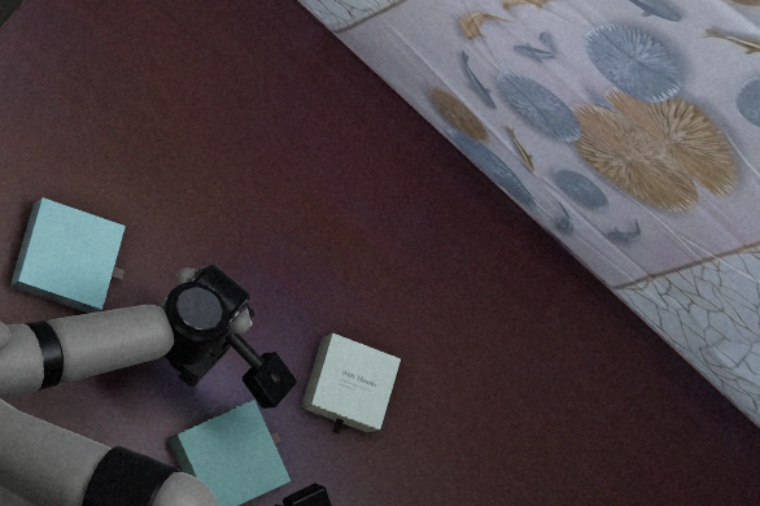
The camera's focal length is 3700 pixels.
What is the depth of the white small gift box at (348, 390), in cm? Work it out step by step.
Physical size ≈ 9.8 cm
Endpoints: (336, 433), (362, 344)
Size in pixels = √((362 - 336)² + (433 - 344)²) = 93 px
Depth = focal length × physical size / size in pixels = 3700 × 9.8 / 93 = 389.9 cm
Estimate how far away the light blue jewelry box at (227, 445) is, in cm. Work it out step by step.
Physical size ≈ 9.3 cm
Endpoints: (214, 416), (251, 499)
Size in pixels = √((251 - 214)² + (499 - 416)²) = 91 px
Depth = focal length × physical size / size in pixels = 3700 × 9.3 / 91 = 378.1 cm
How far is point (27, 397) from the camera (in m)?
3.803
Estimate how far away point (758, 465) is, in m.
4.020
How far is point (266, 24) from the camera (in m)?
3.959
